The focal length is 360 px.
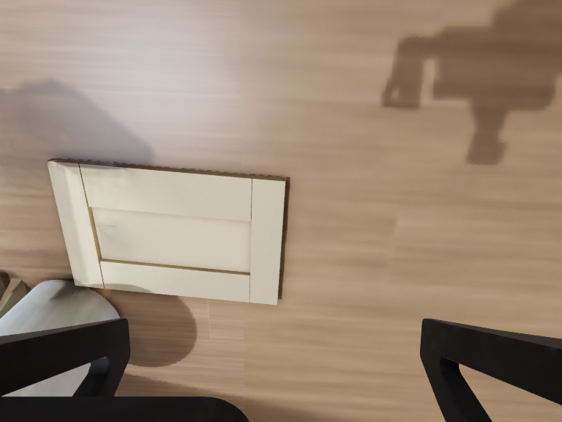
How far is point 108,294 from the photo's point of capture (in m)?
0.558

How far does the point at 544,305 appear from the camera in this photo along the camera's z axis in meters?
0.532

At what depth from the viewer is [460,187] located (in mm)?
458

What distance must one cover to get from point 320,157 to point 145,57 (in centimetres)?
23.3

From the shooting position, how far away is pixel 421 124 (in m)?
0.426

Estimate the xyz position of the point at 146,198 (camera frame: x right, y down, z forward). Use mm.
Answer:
(-175, -17, 467)

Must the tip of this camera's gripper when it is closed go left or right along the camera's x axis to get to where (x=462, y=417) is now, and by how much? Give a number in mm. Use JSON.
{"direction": "right", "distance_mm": 50}

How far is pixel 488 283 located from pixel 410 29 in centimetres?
36.6

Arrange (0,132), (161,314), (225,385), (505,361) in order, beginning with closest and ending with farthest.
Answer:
(505,361) < (0,132) < (161,314) < (225,385)

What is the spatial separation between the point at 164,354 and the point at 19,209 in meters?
0.317

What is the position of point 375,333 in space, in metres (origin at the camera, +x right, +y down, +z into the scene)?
(0.150, 0.195, 0.569)

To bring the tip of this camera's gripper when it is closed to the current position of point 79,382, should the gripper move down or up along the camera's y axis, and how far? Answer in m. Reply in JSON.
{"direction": "down", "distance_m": 0.175}

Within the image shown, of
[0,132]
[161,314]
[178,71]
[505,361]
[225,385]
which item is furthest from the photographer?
[225,385]

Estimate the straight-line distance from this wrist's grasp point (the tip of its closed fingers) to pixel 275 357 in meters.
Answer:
0.519

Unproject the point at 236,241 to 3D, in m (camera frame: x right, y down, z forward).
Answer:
(-0.061, 0.042, 0.496)

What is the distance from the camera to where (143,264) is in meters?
0.515

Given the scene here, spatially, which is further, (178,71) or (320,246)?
(320,246)

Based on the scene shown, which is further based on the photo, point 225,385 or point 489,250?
point 225,385

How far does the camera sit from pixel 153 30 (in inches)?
15.52

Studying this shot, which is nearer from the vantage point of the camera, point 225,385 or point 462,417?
point 462,417

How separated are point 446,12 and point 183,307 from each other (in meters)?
0.520

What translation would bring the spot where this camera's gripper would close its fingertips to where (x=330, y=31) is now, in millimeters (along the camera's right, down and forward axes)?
(55, -237, 266)

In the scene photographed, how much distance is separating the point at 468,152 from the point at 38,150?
542 mm

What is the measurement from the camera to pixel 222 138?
443 mm

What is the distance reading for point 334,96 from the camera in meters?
0.416

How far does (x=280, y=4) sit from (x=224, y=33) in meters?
0.067

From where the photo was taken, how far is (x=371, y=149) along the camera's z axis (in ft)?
1.448
